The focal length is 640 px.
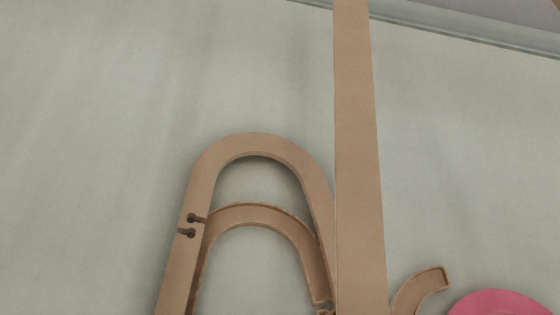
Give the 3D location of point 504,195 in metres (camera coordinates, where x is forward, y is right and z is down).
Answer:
(0.389, 0.137, 0.023)

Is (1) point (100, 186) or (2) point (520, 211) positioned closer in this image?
(1) point (100, 186)

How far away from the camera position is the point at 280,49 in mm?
428

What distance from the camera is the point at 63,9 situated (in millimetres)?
412

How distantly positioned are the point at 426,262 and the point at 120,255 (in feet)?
0.532

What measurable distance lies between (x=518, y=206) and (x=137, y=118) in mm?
232

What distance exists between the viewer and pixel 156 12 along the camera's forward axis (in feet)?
1.401

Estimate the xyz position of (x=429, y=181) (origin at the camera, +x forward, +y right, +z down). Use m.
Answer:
(0.384, 0.090, 0.014)

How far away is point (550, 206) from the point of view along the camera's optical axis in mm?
390

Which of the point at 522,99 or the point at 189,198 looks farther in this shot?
the point at 522,99

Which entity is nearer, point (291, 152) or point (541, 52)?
point (291, 152)

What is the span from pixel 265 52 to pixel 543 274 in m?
0.217

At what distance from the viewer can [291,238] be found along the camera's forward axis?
337mm

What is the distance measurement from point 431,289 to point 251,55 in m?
0.188

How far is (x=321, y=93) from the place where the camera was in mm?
411

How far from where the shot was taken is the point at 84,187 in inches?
13.30

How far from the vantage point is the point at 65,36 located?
0.399 m
